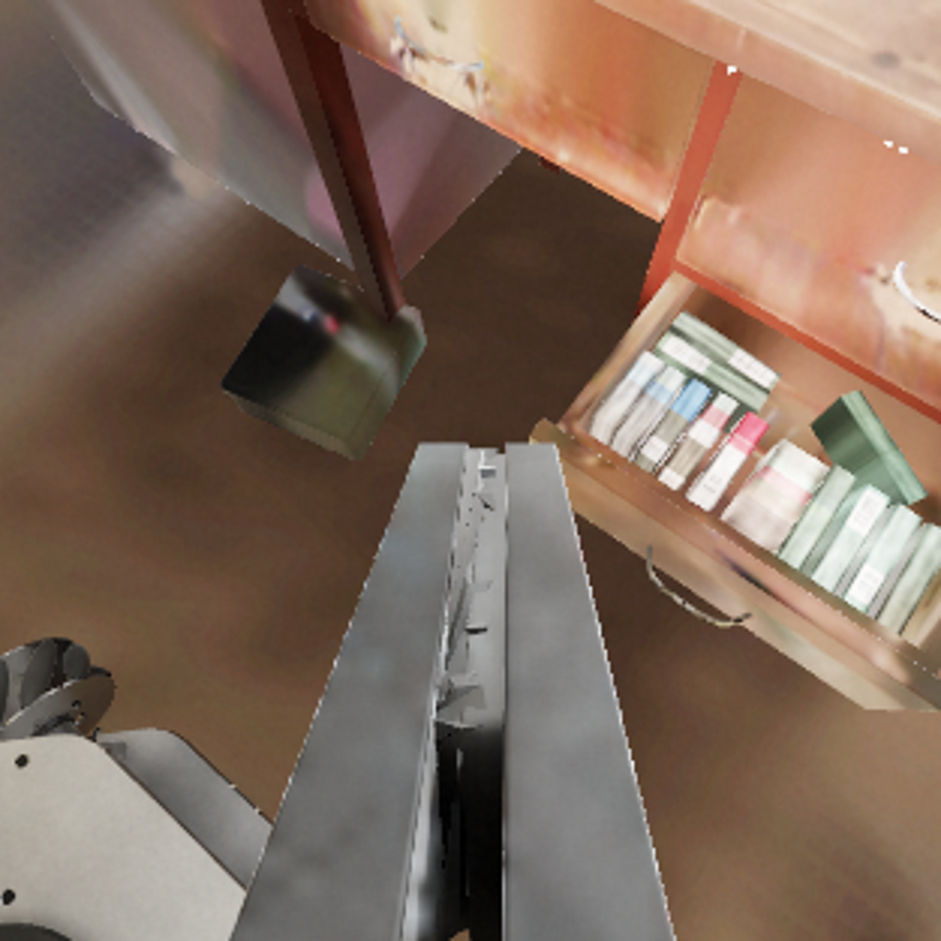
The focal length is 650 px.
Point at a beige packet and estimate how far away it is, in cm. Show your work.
Location: (765, 512)
Opposite edges: (749, 476), (801, 511)
Apparent span = sqrt((801 - 749)^2 + (511 - 476)^2) = 63 px
Actual span ≈ 4.5 cm
Depth = focal length * actual span / apparent span = 650 * 4.5 / 63 = 46.4 cm
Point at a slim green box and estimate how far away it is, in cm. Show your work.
Location: (834, 428)
Opposite edges: (832, 406), (898, 504)
Apparent span = sqrt((898 - 832)^2 + (504 - 406)^2) = 118 px
Actual span ≈ 8.9 cm
Depth = focal length * actual span / apparent span = 650 * 8.9 / 118 = 49.0 cm
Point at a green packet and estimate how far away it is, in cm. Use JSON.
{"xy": [720, 377], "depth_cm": 51.2}
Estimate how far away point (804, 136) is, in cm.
36.2
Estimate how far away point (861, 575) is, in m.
0.46
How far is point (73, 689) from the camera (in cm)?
79.3
